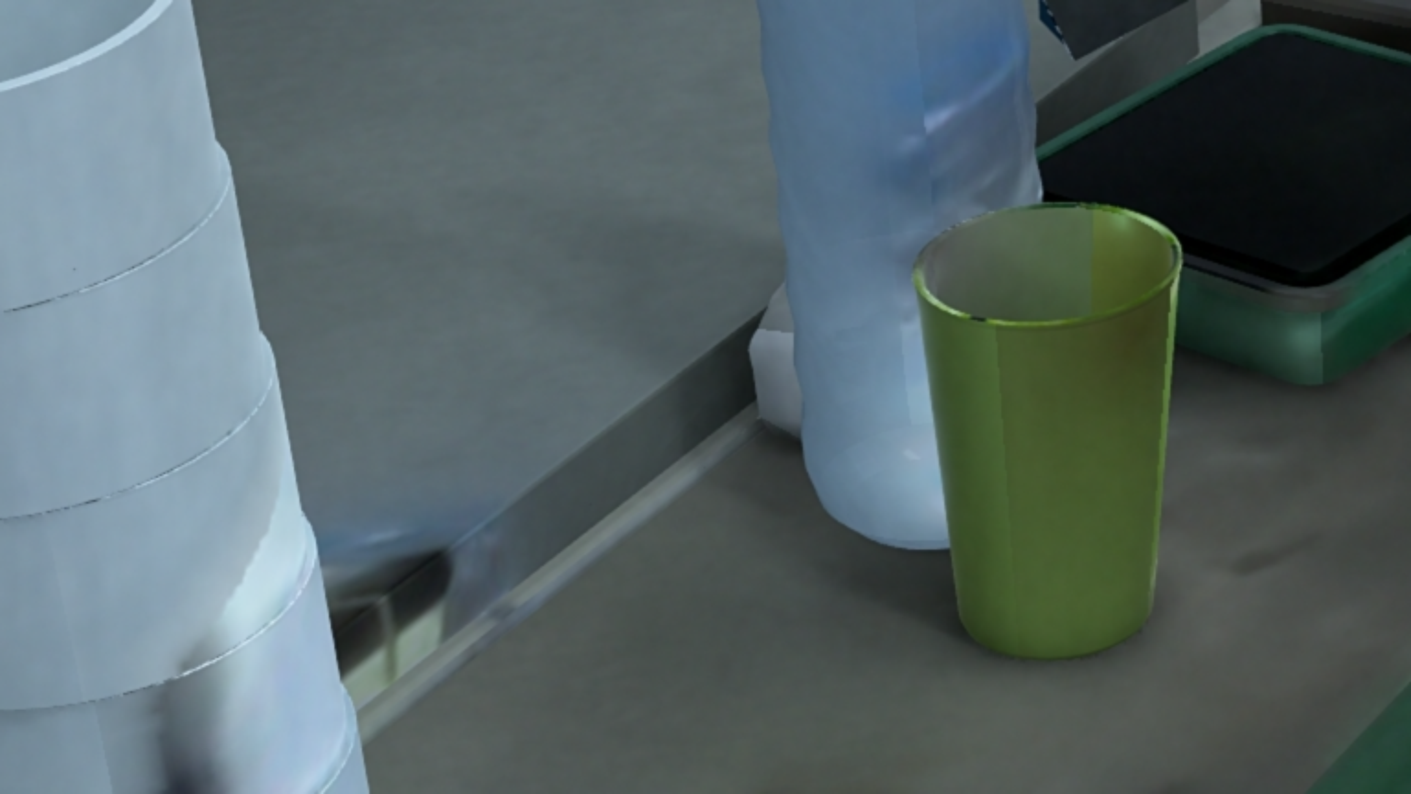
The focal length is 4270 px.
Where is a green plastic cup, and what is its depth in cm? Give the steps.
Pixel: (1044, 346)
Endpoints: (1047, 202), (1047, 659)
Size in pixels = 659 - 202 = 457 px
True size ~ 13.3 cm
Distance from the camera = focal length * true size / size in pixels = 4270 * 13.3 / 457 = 124.3 cm
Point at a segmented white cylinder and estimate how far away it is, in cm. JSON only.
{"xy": [68, 570], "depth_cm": 89.8}
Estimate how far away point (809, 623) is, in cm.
127.7
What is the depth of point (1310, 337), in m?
1.360
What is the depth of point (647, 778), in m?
1.213
